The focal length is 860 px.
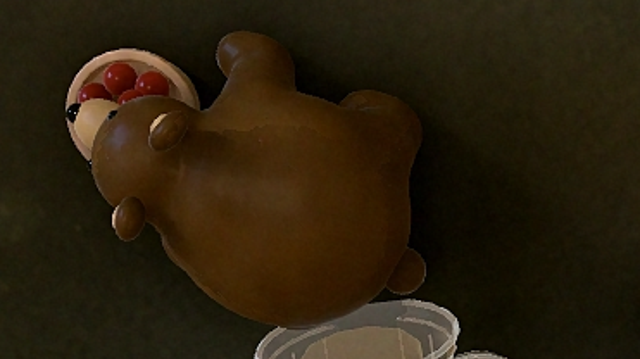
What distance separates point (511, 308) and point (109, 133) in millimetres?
58

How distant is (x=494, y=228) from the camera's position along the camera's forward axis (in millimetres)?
113

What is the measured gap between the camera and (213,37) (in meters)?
0.111

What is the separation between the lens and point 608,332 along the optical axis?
0.114 meters

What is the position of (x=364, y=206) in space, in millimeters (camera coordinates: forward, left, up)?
(91, -5, -3)

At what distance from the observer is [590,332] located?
115 millimetres

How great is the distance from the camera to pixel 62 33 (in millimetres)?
113

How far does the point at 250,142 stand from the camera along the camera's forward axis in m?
0.090

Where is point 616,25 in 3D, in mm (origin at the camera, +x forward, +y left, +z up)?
(105, -37, 19)

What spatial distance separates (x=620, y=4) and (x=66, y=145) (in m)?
0.073

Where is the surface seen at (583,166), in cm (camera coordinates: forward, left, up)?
(10.9, -3.4, 0.2)

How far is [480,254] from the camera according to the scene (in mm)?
114

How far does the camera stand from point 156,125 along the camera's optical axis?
8.8 centimetres

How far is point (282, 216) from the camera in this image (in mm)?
89

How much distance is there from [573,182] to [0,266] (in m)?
0.079

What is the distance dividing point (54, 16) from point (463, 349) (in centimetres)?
6.9

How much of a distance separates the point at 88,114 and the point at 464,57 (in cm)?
4.6
